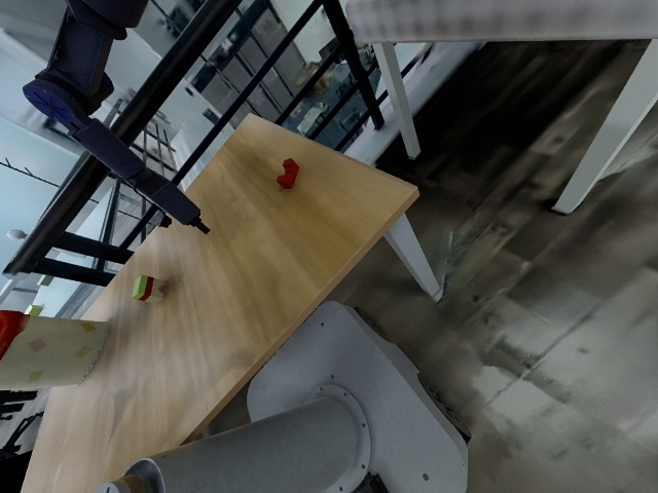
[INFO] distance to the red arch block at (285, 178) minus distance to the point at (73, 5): 24.0 centimeters
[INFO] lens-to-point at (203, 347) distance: 42.7 centimeters
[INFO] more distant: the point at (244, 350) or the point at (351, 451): the point at (351, 451)
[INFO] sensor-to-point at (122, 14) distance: 23.5 centimeters
